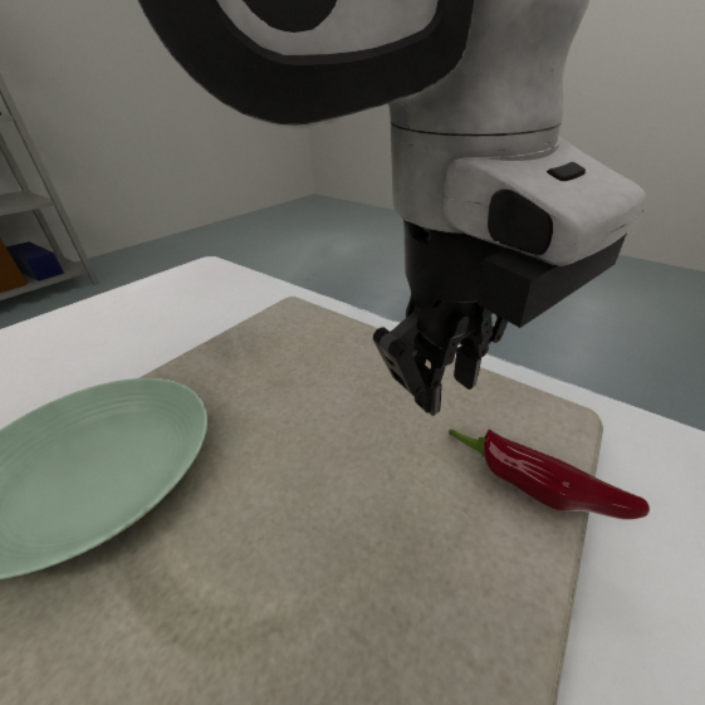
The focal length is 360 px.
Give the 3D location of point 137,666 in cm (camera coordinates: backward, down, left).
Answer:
(-26.4, 19.4, 13.0)

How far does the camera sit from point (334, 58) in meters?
0.107

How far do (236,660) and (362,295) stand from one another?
6.795ft

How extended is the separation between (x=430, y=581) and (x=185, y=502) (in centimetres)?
21.9

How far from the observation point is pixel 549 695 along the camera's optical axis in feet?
0.762

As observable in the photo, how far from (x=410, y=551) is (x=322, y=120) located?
303 millimetres

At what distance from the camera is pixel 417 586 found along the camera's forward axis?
0.278 meters

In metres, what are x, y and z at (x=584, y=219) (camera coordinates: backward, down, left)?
(-0.124, -0.052, -0.092)

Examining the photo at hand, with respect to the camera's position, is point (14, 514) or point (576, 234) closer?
point (576, 234)

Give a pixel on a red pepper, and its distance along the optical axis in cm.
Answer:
[544,476], 29.7 cm

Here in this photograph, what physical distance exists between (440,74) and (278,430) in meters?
0.354

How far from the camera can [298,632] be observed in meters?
0.266

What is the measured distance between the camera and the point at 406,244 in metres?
0.213

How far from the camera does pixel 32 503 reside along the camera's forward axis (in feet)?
1.161

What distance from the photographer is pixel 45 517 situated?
34.3 cm

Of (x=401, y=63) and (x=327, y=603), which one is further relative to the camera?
(x=327, y=603)

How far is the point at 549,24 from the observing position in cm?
11.5

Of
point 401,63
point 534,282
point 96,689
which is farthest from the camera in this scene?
point 96,689
